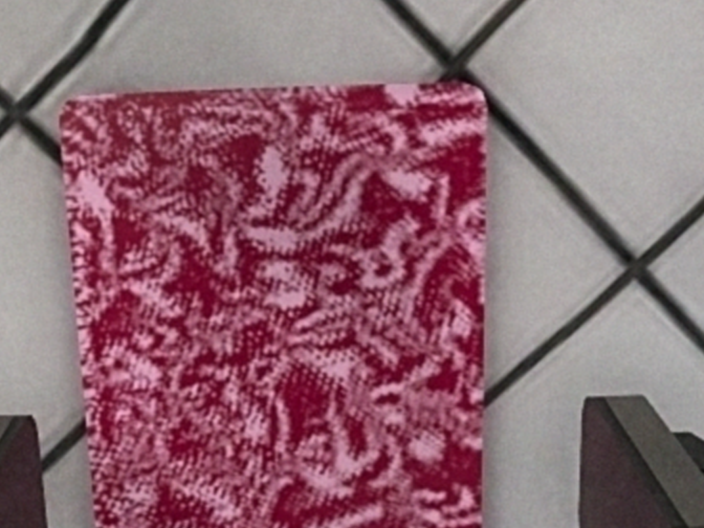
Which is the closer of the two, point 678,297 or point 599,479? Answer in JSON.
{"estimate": "point 599,479"}

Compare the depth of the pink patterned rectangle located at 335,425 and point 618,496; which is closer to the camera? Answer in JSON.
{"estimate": "point 618,496"}

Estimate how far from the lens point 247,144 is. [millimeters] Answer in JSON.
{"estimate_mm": 167}

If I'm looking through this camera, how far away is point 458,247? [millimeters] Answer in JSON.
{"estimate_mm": 171}

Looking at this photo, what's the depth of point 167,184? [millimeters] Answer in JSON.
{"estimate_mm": 167}

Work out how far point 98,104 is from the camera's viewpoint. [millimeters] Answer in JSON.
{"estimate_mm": 162}

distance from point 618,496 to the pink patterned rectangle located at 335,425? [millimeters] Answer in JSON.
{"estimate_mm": 54}

